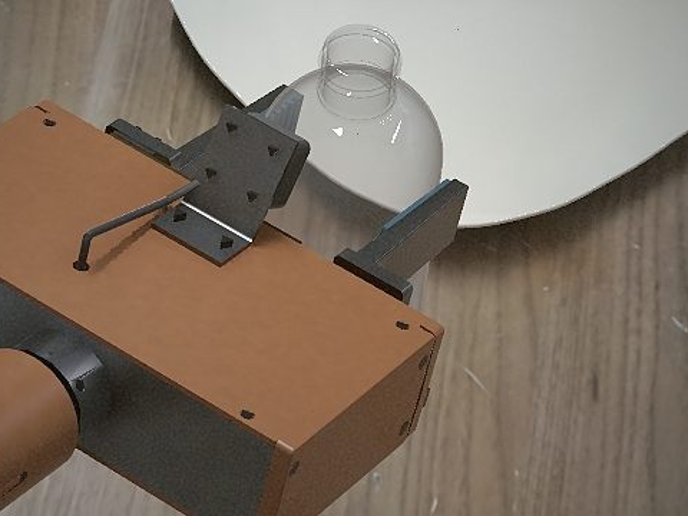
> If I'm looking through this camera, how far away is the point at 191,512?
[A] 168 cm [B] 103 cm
B
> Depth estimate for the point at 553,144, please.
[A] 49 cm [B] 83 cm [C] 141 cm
C
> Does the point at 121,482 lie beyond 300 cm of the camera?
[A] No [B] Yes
A
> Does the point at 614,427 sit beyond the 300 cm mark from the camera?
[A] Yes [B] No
B
